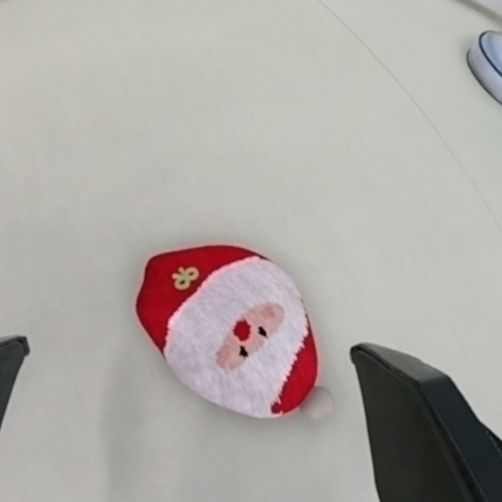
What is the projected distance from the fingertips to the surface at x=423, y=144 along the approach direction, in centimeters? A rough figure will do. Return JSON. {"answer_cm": 16}
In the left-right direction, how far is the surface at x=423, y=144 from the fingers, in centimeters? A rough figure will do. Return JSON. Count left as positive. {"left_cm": -14}
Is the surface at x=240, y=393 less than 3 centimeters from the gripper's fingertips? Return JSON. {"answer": false}
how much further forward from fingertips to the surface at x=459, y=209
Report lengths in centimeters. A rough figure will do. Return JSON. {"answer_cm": 13}
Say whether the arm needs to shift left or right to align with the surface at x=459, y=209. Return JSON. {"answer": "right"}
